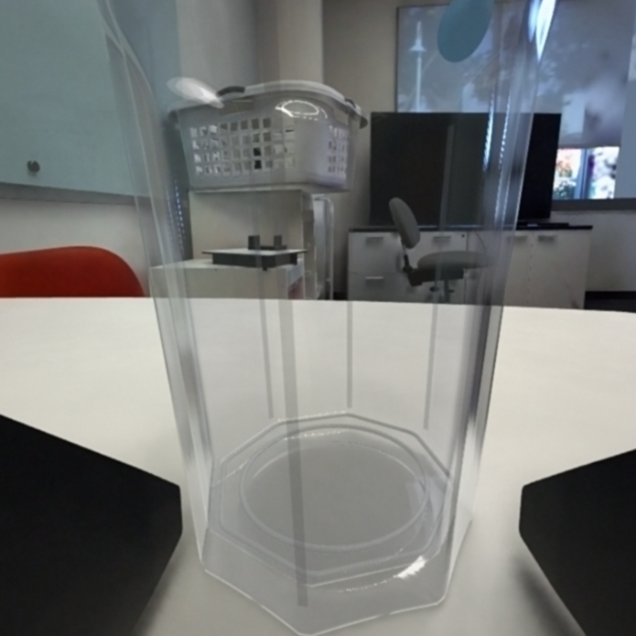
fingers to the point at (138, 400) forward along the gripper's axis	78mm
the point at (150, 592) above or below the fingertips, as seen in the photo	below
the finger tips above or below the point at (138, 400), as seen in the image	below
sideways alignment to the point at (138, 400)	left by 85mm
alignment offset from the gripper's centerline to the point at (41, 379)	left by 143mm, then down by 10mm
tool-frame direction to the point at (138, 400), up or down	down
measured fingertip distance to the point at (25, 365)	205mm
